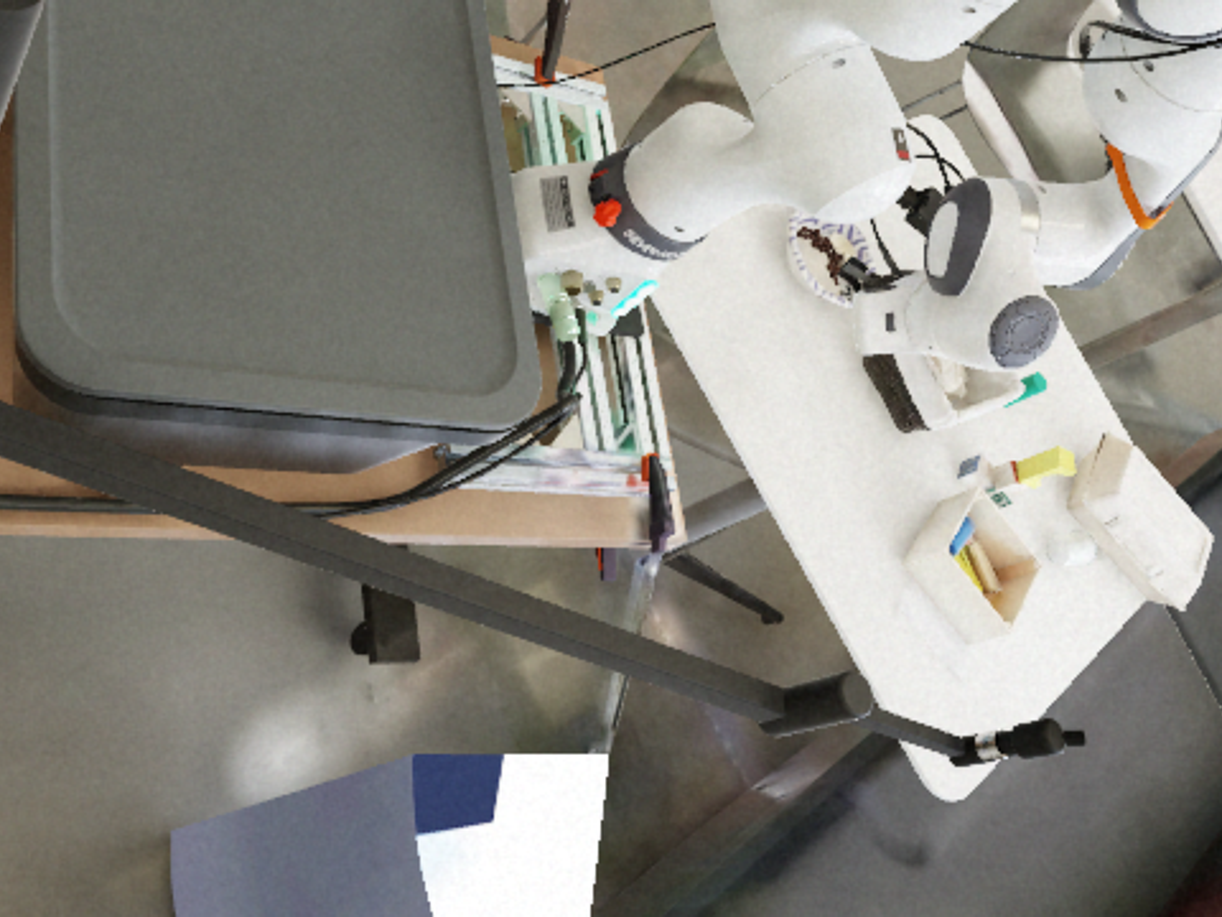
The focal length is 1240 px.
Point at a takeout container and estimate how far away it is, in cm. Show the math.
Position in the image: (1151, 515)
Opposite edges: (1084, 458), (1198, 588)
Apparent span = sqrt((1198 - 1084)^2 + (588 - 458)^2) = 173 px
Actual span: about 22.4 cm
Distance from the camera = focal length * actual span / apparent span = 1240 * 22.4 / 173 = 160.6 cm
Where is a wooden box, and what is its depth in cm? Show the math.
Position in the image: (1014, 556)
Opposite edges: (931, 514), (1018, 620)
Apparent span = sqrt((1018 - 931)^2 + (620 - 514)^2) = 137 px
Actual span: about 15.9 cm
Distance from the camera = focal length * actual span / apparent span = 1240 * 15.9 / 137 = 143.9 cm
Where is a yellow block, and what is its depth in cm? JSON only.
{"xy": [1062, 462], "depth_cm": 151.7}
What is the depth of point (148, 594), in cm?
172.8
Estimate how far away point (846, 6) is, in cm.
94.8
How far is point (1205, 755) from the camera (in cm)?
214.3
